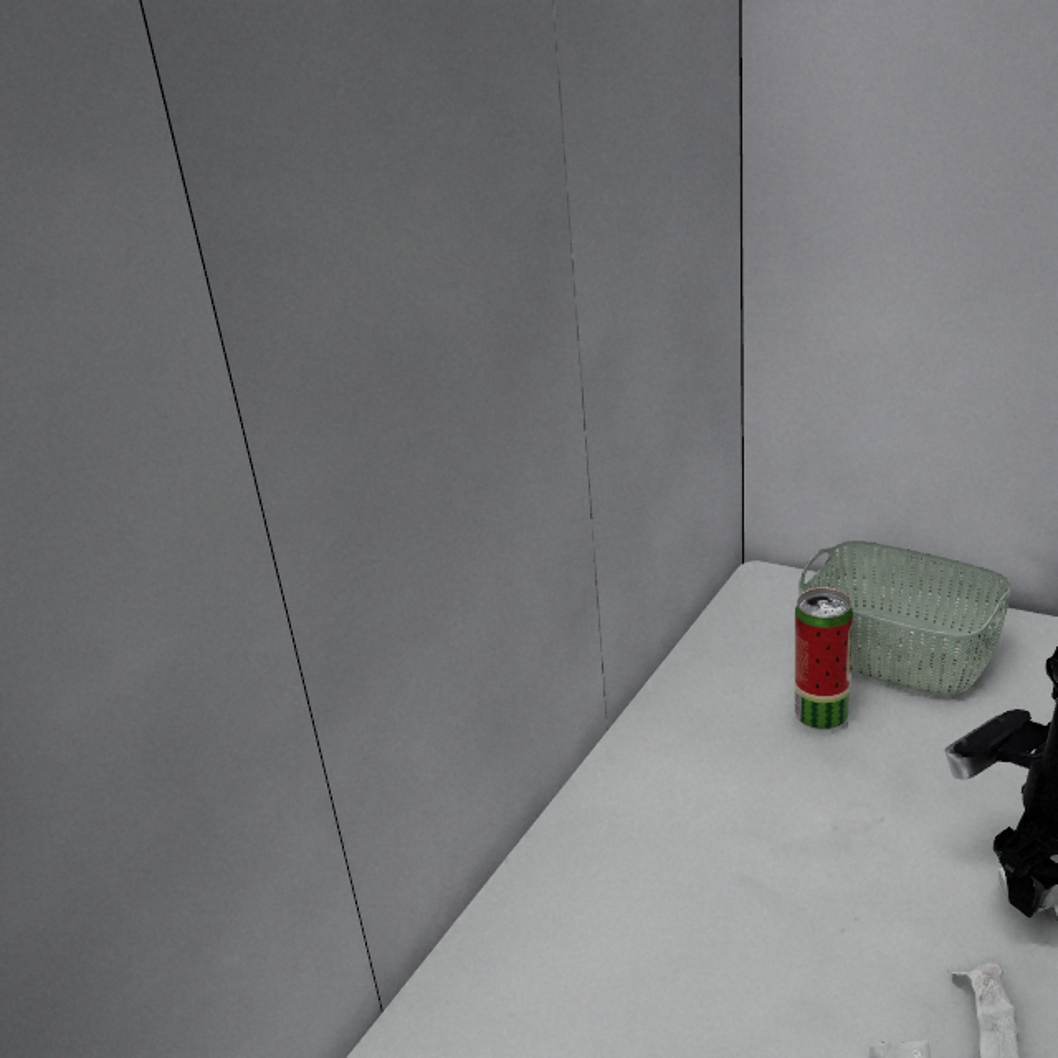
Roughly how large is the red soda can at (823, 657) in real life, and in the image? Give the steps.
True size ≈ 15.0 cm
Edge pixels: (822, 730), (824, 588)
Apparent size = √((824 - 822)² + (730 - 588)²) = 142 px
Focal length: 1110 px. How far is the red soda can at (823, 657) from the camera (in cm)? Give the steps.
Depth = focal length · true size / apparent size = 1110 · 15.0 / 142 = 117.3 cm
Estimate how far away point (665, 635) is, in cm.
131.1
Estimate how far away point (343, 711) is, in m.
0.809
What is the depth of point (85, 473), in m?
0.588
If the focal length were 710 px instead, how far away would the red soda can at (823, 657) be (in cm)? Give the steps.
Depth = focal length · true size / apparent size = 710 · 15.0 / 142 = 75.0 cm
